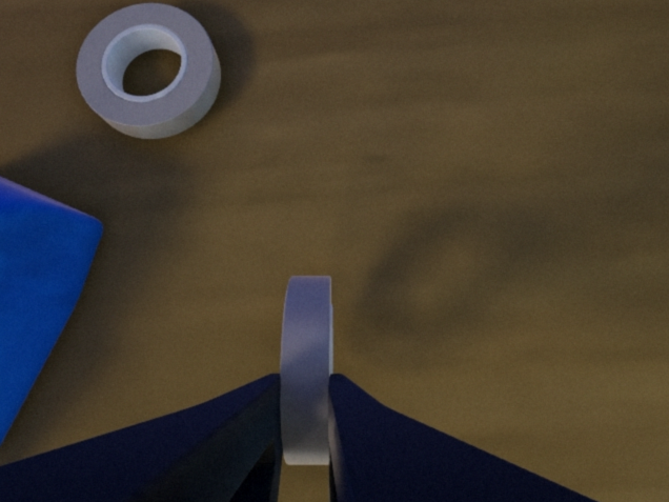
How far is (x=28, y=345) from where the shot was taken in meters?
0.13

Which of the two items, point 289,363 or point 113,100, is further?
point 113,100

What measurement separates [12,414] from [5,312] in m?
0.04

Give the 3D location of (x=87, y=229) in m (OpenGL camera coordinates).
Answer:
(-0.082, 0.007, -0.144)

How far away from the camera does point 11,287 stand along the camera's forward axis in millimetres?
123

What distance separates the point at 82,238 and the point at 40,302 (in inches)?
0.92

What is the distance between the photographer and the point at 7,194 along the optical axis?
0.411ft

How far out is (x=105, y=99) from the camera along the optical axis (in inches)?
5.86

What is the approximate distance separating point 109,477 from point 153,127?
138 millimetres

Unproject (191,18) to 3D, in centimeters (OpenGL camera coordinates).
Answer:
(-5.1, 8.3, -15.5)

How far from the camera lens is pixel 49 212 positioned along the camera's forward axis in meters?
0.13

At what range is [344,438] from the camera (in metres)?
0.04

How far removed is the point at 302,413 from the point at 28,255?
97mm

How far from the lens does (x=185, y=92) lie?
14.9 cm

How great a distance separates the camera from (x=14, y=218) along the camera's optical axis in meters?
0.12

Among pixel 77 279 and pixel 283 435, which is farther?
pixel 77 279

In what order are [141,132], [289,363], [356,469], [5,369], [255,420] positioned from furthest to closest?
[141,132], [5,369], [289,363], [255,420], [356,469]

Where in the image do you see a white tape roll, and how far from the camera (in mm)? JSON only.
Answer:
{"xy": [313, 335], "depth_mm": 89}
